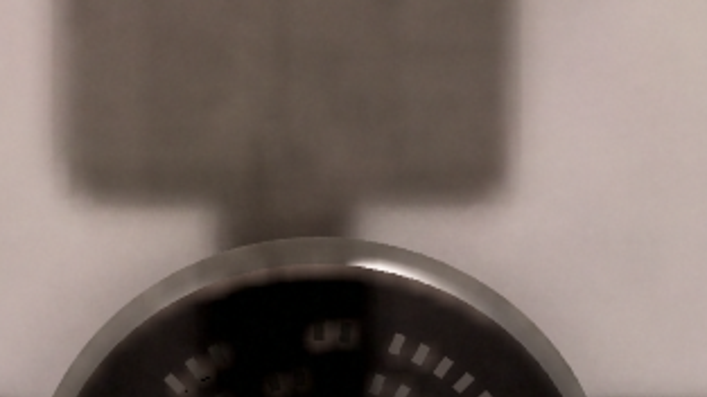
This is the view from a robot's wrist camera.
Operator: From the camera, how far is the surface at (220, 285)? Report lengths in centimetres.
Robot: 12.1 centimetres.
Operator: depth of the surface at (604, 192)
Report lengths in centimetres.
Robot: 14.8 centimetres.
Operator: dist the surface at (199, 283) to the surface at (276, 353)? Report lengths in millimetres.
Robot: 9 millimetres.
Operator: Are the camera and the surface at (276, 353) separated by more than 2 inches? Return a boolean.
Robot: True
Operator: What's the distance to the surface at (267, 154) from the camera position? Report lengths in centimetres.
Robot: 14.6 centimetres.
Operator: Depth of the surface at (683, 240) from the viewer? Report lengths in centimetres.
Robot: 14.9 centimetres.
